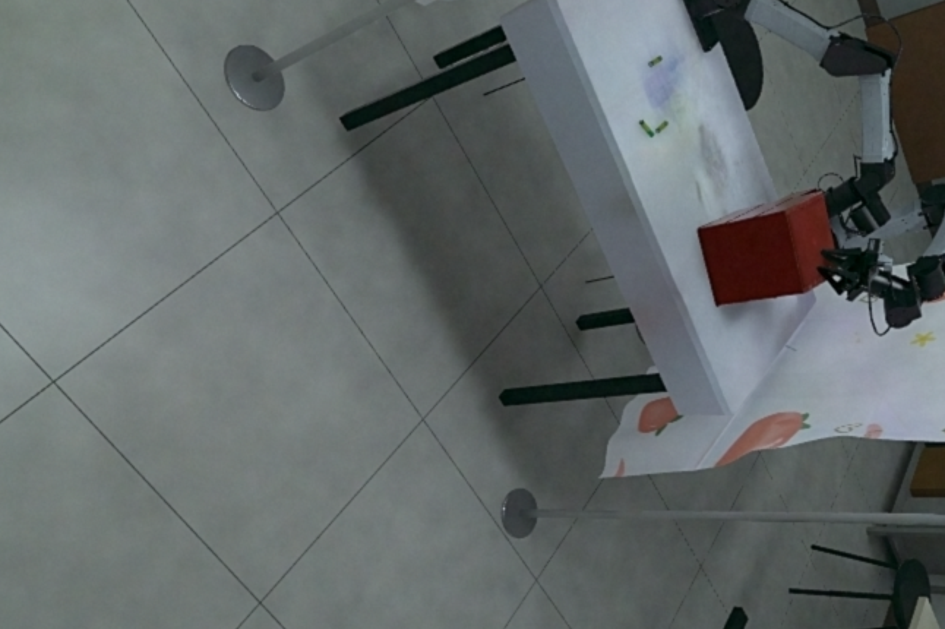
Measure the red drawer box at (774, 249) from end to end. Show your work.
True size ~ 28.4 cm
Edge pixels: (705, 266), (832, 235)
Apparent size = sqrt((832 - 705)**2 + (266 - 235)**2) = 131 px
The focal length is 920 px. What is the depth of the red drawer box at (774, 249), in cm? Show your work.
Distance = focal length * true size / apparent size = 920 * 28.4 / 131 = 199.5 cm
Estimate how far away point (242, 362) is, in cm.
193.6
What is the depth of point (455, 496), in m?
2.378
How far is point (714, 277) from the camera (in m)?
1.996
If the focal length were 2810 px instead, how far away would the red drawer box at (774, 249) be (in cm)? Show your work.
Distance = focal length * true size / apparent size = 2810 * 28.4 / 131 = 609.2 cm
